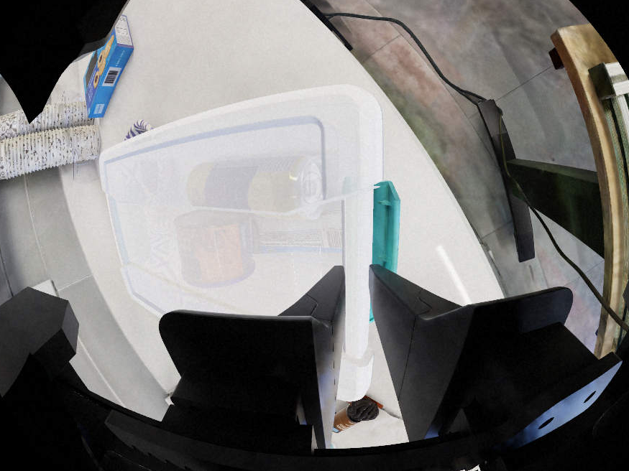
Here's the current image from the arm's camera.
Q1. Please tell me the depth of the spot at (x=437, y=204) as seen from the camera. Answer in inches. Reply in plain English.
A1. Along the camera's viewing axis, the spot at (x=437, y=204) is 8.2 inches out.

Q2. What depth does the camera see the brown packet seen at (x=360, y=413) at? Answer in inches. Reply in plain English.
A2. The z-distance from the camera to the brown packet seen at (x=360, y=413) is 11.6 inches.

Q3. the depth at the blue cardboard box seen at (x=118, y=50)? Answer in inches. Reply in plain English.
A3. Along the camera's viewing axis, the blue cardboard box seen at (x=118, y=50) is 11.7 inches out.

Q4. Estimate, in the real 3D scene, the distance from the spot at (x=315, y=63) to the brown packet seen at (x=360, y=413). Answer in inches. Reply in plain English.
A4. The segment joining the spot at (x=315, y=63) and the brown packet seen at (x=360, y=413) has a length of 16.8 inches.

